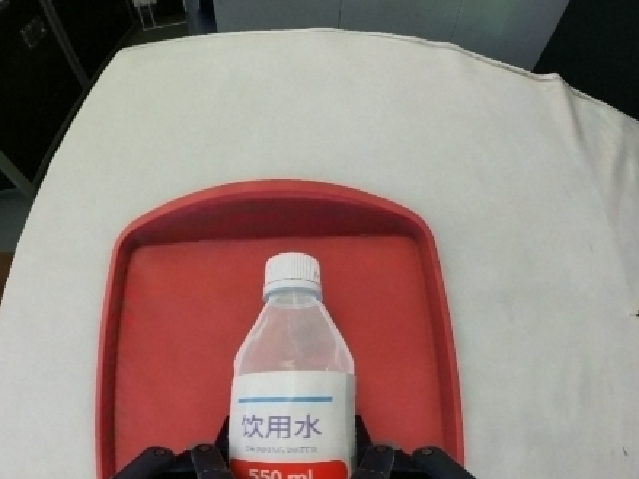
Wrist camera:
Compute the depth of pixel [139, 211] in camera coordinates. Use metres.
roughly 0.263 metres
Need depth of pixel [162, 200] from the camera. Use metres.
roughly 0.270 metres
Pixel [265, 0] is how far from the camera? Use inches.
roughly 33.1 inches
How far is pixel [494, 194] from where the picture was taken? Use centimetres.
roughly 30.1 centimetres
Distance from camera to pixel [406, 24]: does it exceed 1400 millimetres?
nope
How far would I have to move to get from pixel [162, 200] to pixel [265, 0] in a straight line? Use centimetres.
roughly 92.2 centimetres
